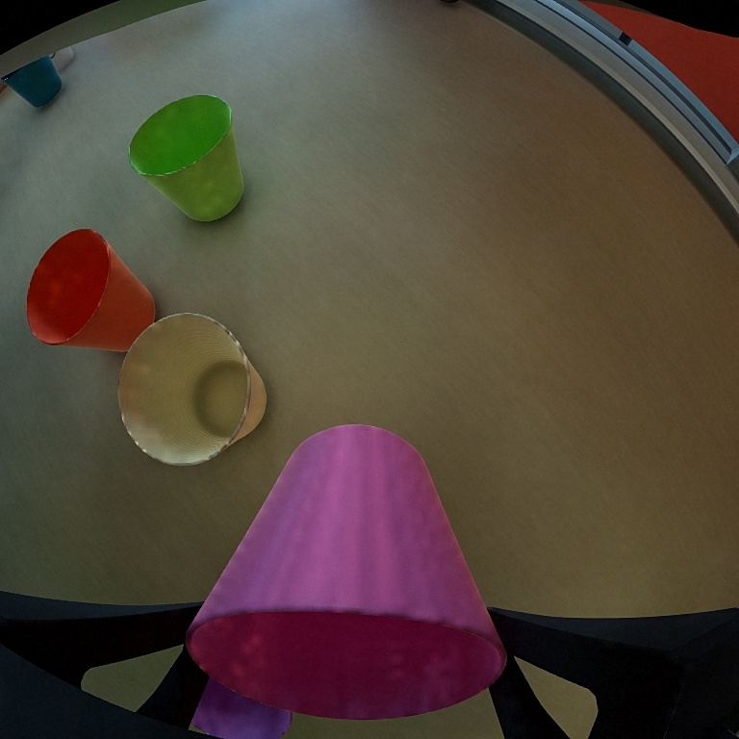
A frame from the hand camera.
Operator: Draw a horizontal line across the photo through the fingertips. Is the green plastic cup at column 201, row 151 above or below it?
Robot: above
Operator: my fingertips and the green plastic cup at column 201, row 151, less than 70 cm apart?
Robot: yep
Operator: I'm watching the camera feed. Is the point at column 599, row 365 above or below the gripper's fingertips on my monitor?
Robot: above
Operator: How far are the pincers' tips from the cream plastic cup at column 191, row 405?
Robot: 20.0 cm
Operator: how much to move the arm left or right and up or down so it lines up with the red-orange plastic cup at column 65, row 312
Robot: left: 21.6 cm, up: 13.1 cm
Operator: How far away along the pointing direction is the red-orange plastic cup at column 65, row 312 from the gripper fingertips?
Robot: 10.5 cm
